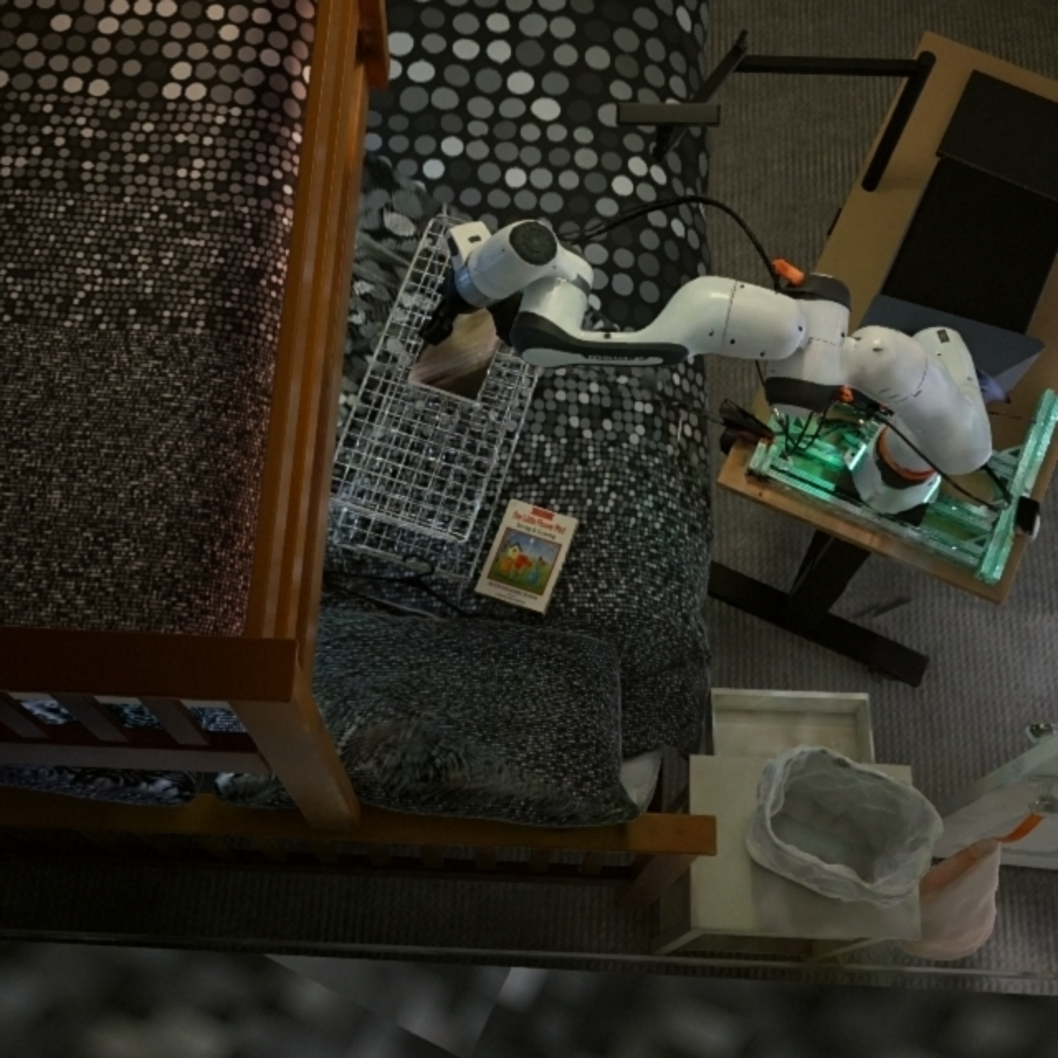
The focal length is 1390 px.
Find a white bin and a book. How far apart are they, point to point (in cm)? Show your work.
White bin: pixel (824, 830), depth ≈ 240.7 cm
Book: pixel (536, 569), depth ≈ 251.9 cm
Offset across the image ≈ 67.0 cm
Depth offset = 251.9 − 240.7 = 11.2 cm
Straight-line distance = √(offset across the image² + depth offset²) = √(67.0² + 11.2²) = 67.9 cm
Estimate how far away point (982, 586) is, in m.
2.60
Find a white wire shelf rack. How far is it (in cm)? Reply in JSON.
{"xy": [405, 523], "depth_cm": 218.2}
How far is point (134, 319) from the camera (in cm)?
168.5
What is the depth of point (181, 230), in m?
1.74
